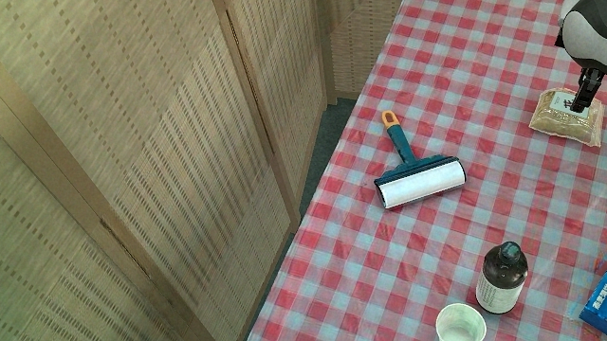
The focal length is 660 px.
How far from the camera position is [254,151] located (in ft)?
5.232

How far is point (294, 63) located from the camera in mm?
1826

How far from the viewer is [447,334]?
1.078m

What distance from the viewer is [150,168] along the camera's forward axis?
117.9 centimetres

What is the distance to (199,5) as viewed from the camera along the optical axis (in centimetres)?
119.6

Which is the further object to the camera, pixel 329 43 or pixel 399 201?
pixel 329 43

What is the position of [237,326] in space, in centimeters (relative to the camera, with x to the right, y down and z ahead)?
(-17.9, 42.4, 178.4)

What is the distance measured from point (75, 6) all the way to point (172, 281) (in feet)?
2.133

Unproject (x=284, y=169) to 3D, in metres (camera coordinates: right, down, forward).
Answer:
(-0.054, -0.004, 1.821)

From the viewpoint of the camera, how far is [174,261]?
53.21 inches

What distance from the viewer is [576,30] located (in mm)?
898

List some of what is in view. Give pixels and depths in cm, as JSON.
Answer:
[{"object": "snack packet", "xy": [549, 122], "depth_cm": 123.6}, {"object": "dark brown bottle", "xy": [506, 281], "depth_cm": 96.7}]

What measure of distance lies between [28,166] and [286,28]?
944 mm

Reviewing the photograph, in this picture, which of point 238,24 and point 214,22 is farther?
point 238,24

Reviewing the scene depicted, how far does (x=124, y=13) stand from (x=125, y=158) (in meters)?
0.241

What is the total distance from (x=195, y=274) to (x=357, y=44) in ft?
3.028

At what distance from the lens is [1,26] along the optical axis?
0.799 metres

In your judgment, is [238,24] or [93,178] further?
[238,24]
